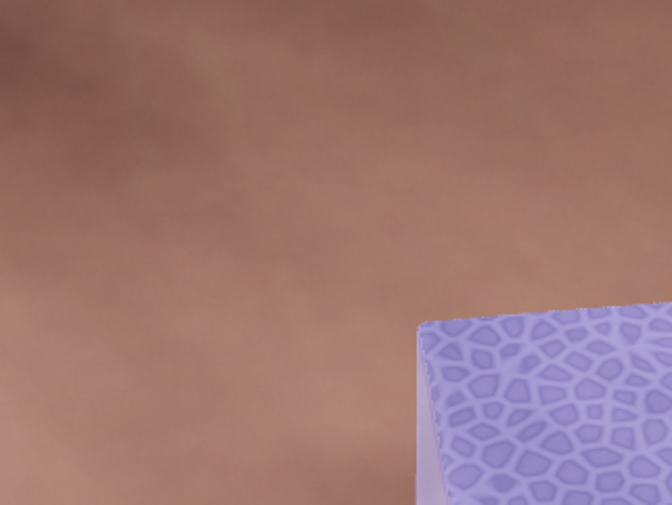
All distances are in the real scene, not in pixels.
[INFO] line length point column 421, row 470 to point column 455, row 49: 15.6 cm
[INFO] farther item, point column 520, row 290 vs point column 421, row 470: point column 520, row 290
[INFO] camera depth of point column 472, row 468: 30.7 cm
[INFO] farther one between point column 465, row 401 and point column 178, row 501: point column 178, row 501
[INFO] point column 222, row 99 depth estimate: 46.8 cm
[INFO] point column 455, row 49 z distance from camera: 47.8 cm
